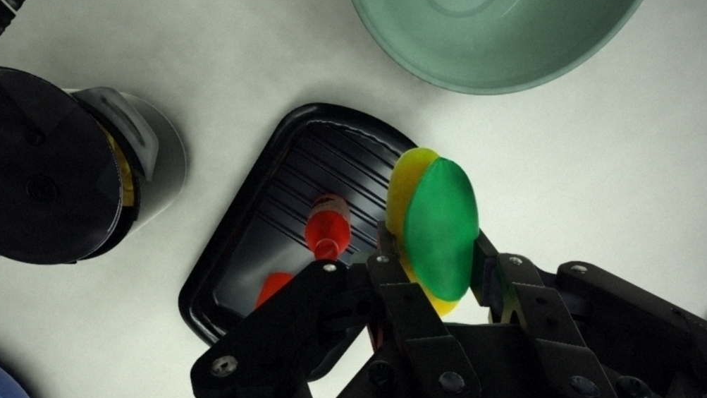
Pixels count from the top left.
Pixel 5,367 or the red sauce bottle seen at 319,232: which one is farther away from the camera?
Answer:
Pixel 5,367.
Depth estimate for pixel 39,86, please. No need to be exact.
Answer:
20 cm.
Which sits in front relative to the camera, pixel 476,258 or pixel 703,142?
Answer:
Pixel 476,258.
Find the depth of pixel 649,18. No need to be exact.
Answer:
27 cm.
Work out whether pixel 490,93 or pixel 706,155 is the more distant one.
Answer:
Pixel 706,155.
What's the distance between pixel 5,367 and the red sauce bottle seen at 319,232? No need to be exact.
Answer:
40 cm.
